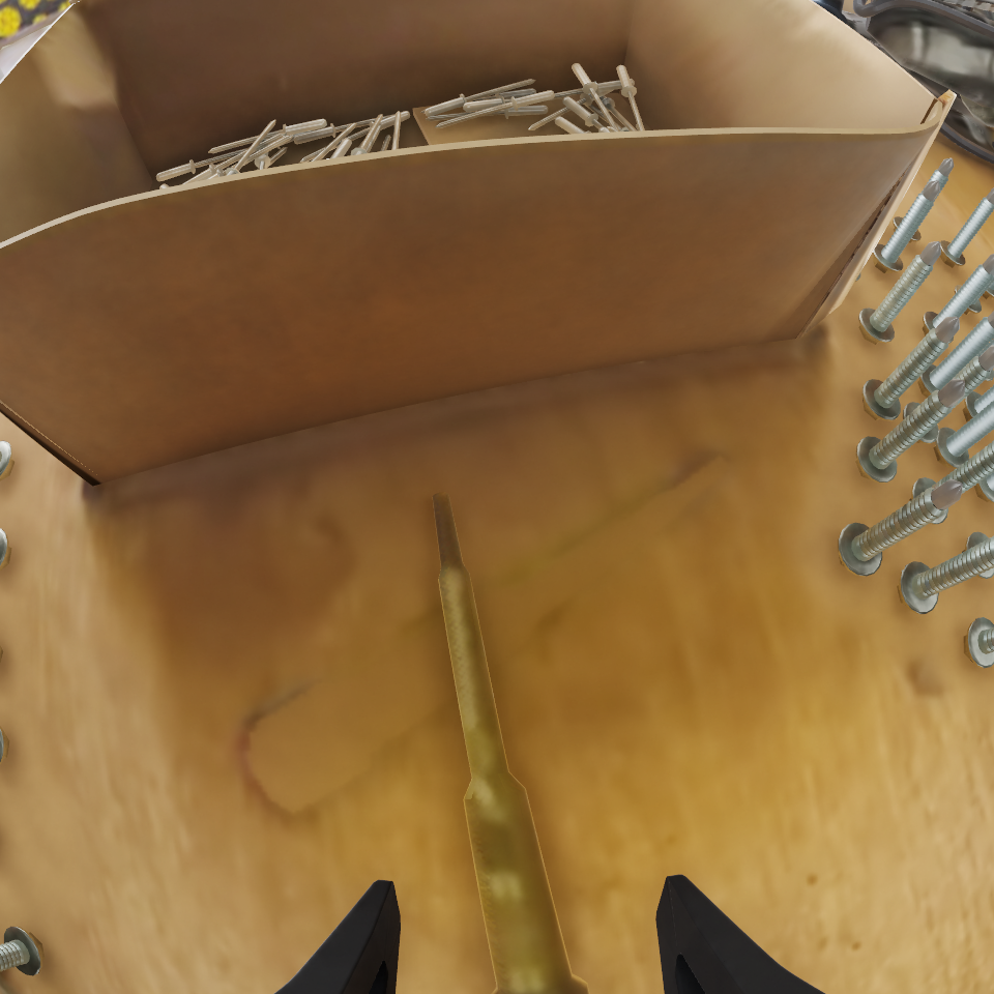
Query: distance gripper fingertips→the yellow screwdriver? Answer in a sentence.
Result: It's 1.3 centimetres.
Query: Which way should I jog the tool to line it up with the spot at (406, 349), left or right? Tell me briefly.
Result: left
Query: How far left/right must the TCP travel to sit in line with the spot at (218, 346)? Answer in a sentence.
Result: It comes to 5.4 centimetres left.
Query: Determine if the end effector, advanced 3 centimetres along its pointing direction, would still be short of the spot at (406, 349).
Result: Yes.
